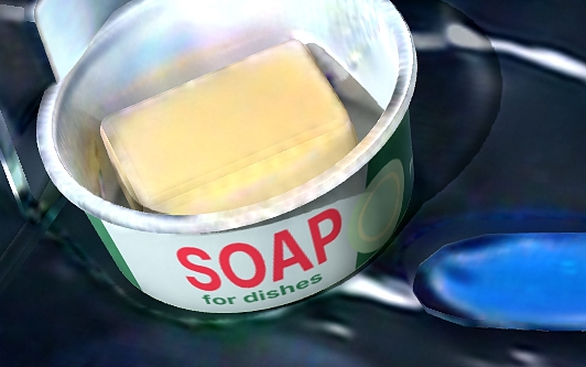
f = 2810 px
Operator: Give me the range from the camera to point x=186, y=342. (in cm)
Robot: Approximately 88.0 centimeters.
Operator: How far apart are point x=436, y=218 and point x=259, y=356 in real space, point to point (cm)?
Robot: Looks like 7.5 centimeters.
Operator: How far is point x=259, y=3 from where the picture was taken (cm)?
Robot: Around 93.1 centimeters.
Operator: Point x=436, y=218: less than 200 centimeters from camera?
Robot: Yes.
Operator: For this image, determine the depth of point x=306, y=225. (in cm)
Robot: 85.5 centimeters or so.
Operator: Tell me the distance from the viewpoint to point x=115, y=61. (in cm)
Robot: Around 92.6 centimeters.
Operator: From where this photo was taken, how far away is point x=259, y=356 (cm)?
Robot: Looks like 86.9 centimeters.
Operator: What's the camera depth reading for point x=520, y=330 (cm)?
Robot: 85.2 centimeters.
